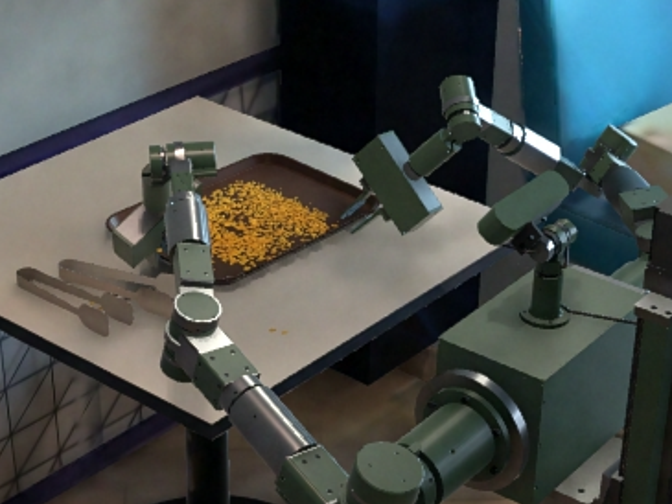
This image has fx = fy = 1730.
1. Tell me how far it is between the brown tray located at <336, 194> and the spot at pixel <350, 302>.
36 centimetres
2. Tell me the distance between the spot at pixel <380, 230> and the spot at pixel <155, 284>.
42 centimetres
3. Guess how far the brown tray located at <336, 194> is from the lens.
302 centimetres
